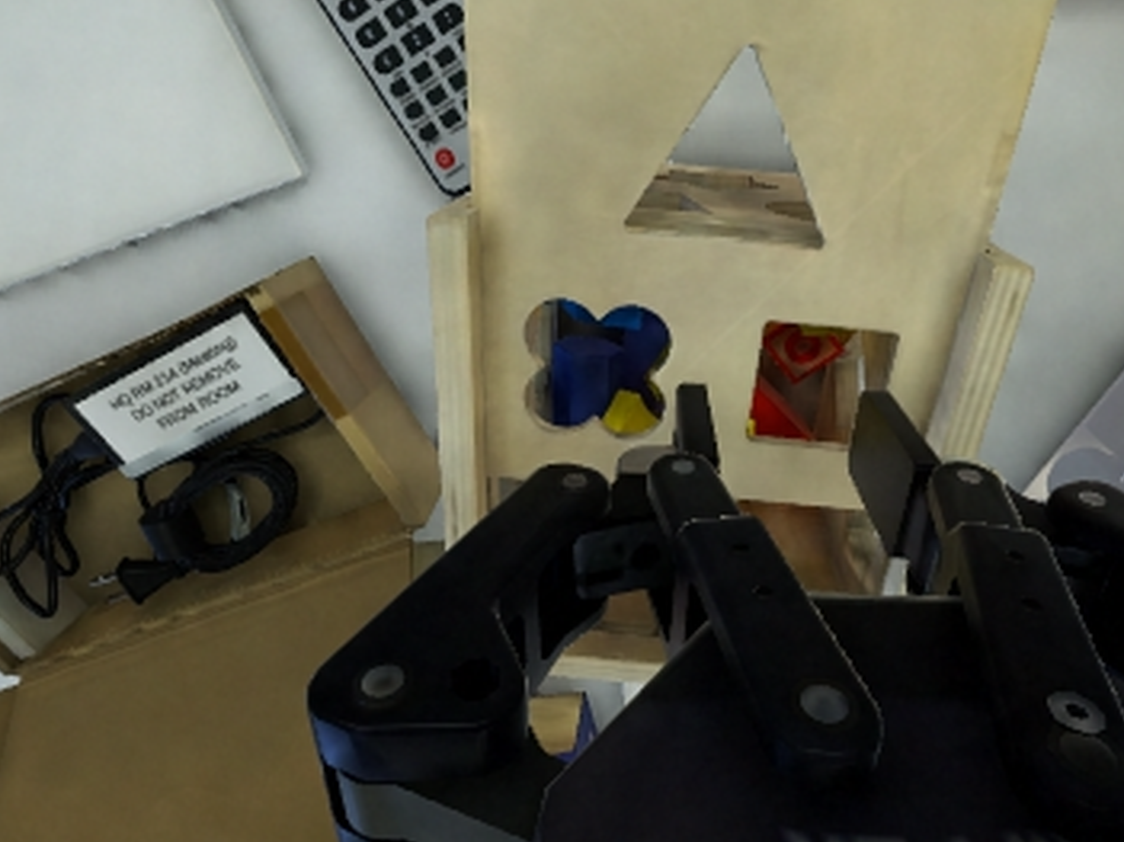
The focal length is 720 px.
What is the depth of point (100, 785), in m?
0.326
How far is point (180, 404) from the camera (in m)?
0.314
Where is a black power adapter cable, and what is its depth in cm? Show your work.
Position in the image: (161, 520)
Endpoints: (144, 535), (297, 493)
Span in the image = sqrt((297 - 144)^2 + (535 - 493)^2) = 159 px
Actual span: about 7.6 cm
Distance from the camera = focal length * actual span / span in the image = 720 * 7.6 / 159 = 34.4 cm
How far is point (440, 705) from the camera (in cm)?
7.6
